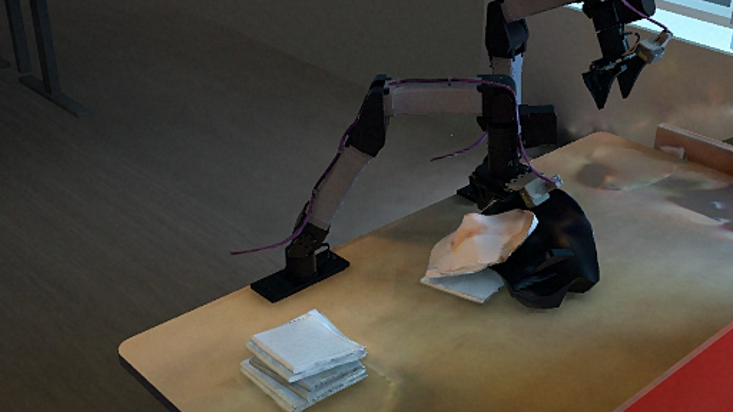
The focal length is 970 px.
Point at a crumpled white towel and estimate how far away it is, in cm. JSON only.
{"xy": [463, 251], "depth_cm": 196.8}
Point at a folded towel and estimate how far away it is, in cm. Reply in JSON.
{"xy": [319, 341], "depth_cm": 172.2}
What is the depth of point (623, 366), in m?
1.78
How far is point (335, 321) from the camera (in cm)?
190.6
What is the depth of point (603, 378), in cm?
175.5
